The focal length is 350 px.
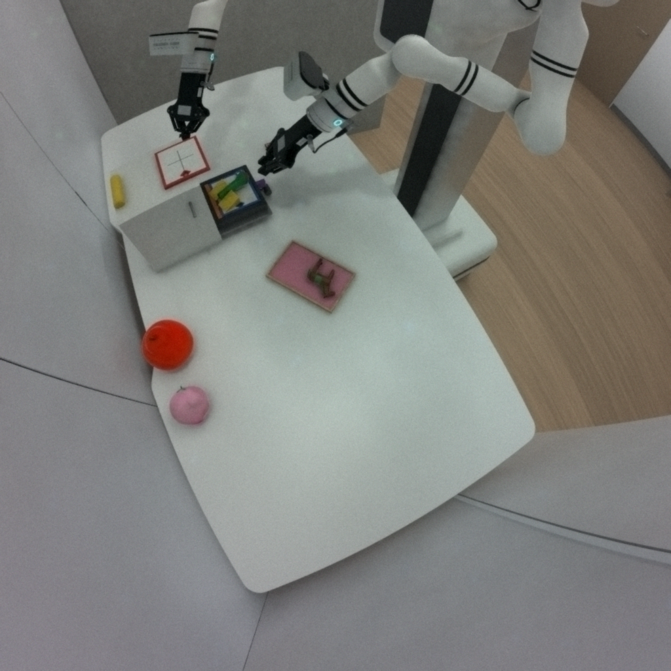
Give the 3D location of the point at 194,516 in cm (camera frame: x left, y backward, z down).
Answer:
(22.0, -46.1, 28.2)

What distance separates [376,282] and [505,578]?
1.696ft

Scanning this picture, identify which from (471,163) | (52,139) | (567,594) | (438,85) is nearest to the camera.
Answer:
(567,594)

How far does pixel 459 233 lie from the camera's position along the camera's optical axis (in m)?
1.165

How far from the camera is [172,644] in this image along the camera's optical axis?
0.712 ft

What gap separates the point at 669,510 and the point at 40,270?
2.429ft

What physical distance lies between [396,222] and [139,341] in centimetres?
56.6

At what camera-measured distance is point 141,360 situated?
22.49 inches

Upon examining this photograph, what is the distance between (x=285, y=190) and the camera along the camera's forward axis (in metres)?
0.687

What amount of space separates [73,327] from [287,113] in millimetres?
731

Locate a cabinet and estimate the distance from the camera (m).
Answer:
(146, 202), 0.465 m

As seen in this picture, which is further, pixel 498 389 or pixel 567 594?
pixel 498 389

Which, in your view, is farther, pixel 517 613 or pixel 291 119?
pixel 291 119

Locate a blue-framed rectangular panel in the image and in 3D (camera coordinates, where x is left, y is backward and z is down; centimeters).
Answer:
(251, 196), at (16.2, -62.4, -27.1)

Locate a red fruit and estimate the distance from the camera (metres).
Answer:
(166, 337), 0.501 metres

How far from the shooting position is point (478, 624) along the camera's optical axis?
0.715 feet

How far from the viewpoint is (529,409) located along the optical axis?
4.357 feet

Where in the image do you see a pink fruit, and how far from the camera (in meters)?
(182, 403), 0.488 meters

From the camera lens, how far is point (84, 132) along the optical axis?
0.604 m

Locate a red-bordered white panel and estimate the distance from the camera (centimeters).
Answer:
(187,152), 49.2 centimeters

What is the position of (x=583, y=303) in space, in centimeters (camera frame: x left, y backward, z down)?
(-131.6, -150.8, -17.2)

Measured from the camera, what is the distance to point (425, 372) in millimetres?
589
